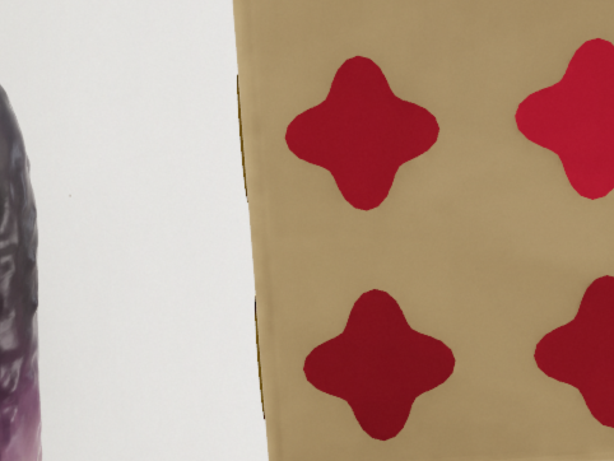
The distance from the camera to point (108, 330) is 49.9 cm.
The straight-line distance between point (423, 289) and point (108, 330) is 38.7 cm.
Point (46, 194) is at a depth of 46.9 cm.
